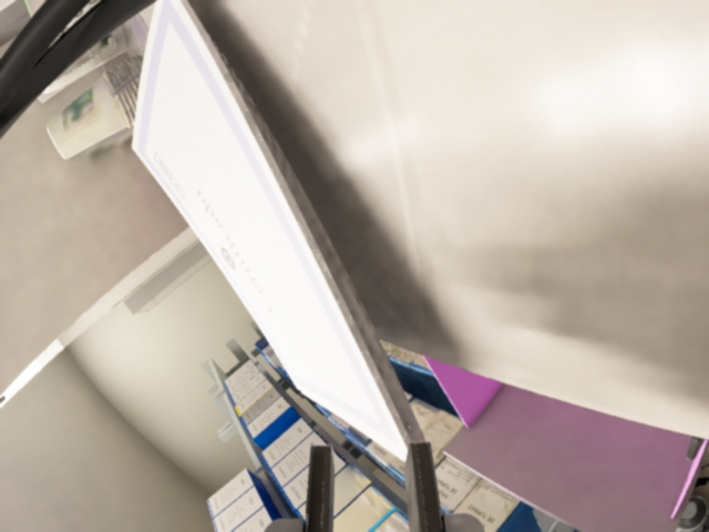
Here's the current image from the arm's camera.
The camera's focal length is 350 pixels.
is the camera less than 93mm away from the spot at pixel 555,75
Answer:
yes
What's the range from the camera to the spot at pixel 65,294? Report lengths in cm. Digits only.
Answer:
30.6
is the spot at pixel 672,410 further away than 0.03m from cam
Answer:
yes
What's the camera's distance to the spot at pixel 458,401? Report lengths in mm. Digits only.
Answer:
557
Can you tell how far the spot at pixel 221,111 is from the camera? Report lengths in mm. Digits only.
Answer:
148
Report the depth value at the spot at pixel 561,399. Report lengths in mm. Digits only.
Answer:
136
